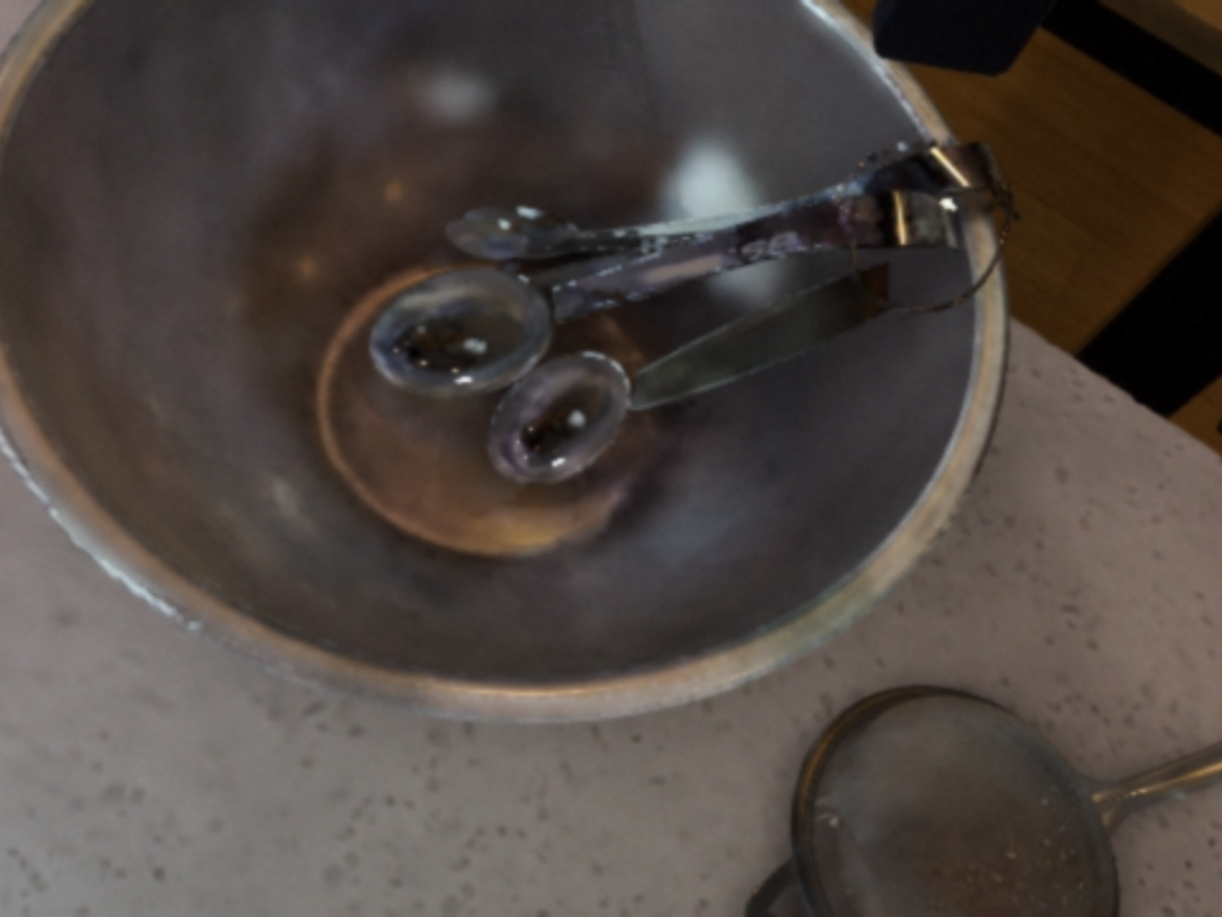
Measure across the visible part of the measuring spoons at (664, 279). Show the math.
True span: about 14.0 cm
Opposite edges: (414, 392), (971, 142)
Apparent span = sqrt((971 - 414)^2 + (392 - 142)^2) = 611 px
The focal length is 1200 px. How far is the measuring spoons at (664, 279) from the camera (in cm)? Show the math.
Distance = focal length * true span / apparent span = 1200 * 14.0 / 611 = 27.5 cm
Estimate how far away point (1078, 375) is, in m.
0.340
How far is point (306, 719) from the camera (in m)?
0.254
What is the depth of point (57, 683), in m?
0.247
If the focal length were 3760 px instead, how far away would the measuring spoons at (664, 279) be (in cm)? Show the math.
Distance = focal length * true span / apparent span = 3760 * 14.0 / 611 = 86.2 cm
